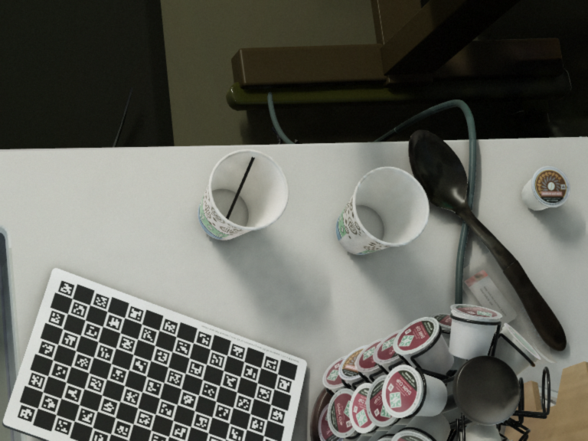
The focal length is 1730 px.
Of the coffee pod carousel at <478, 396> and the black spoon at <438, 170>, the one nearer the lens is the coffee pod carousel.
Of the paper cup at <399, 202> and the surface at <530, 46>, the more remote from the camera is the surface at <530, 46>.
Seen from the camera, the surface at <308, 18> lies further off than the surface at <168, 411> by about 4 feet.
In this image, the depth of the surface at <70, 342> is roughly 6 feet.
